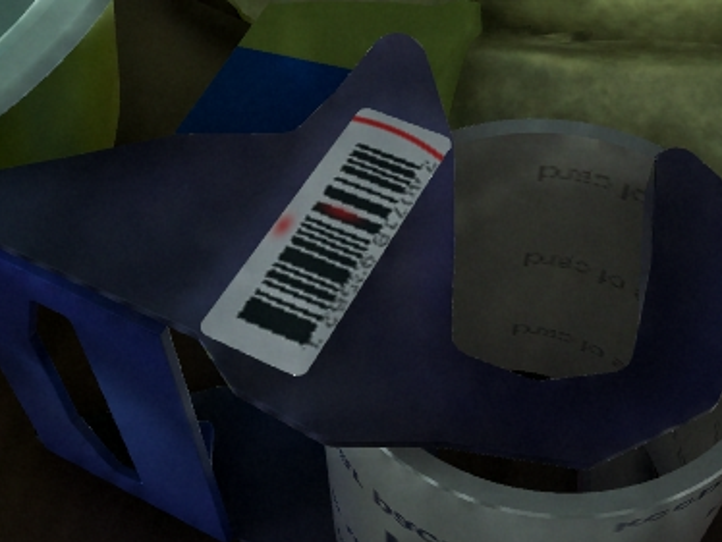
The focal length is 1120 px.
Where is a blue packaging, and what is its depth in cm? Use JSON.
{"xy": [620, 261], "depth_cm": 14.3}
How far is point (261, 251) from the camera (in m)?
0.116
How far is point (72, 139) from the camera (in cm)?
16.3
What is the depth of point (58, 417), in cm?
15.0
